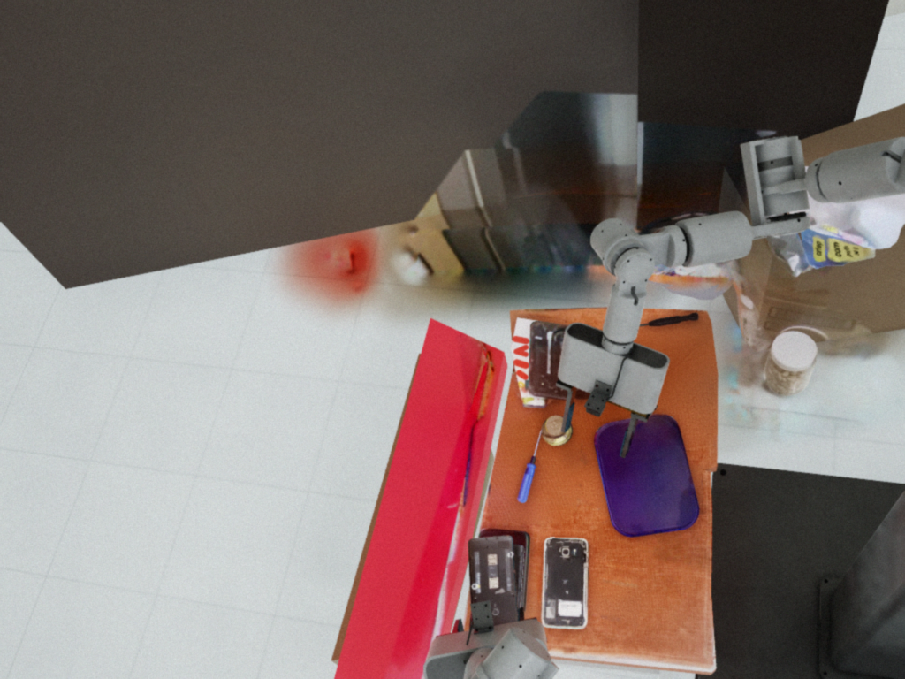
Estimate the actual length of the white framed phone at [562, 586]. [feet] Leave out the unit.
=> 0.5
Please give distance of the white framed phone at [562, 586] from the large dark brown phone at [544, 355]. [feet] Leave out the unit.
=> 1.3
For this image, determine the depth of the large dark brown phone at [544, 355]. [feet] Leave out the unit.
=> 5.6
narrower than 0.49 feet, the white framed phone at [562, 586]? (Y/N)
=> Y
What is the depth value of the white framed phone at [562, 586] in feet? Leave out the unit.
=> 5.0
